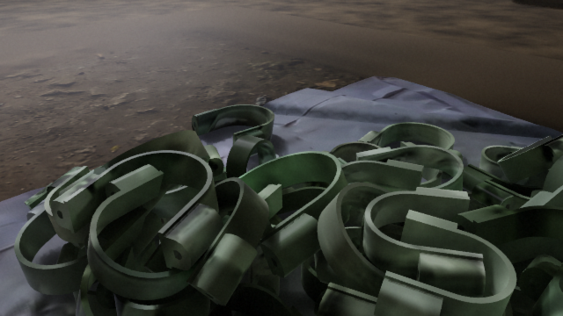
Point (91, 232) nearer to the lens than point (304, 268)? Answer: yes
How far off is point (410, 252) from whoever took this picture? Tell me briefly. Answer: 21.5 centimetres from the camera.
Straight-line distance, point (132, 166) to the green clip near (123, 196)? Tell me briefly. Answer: They're about 3.8 centimetres apart.
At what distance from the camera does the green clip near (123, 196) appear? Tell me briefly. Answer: 25.6 centimetres from the camera.
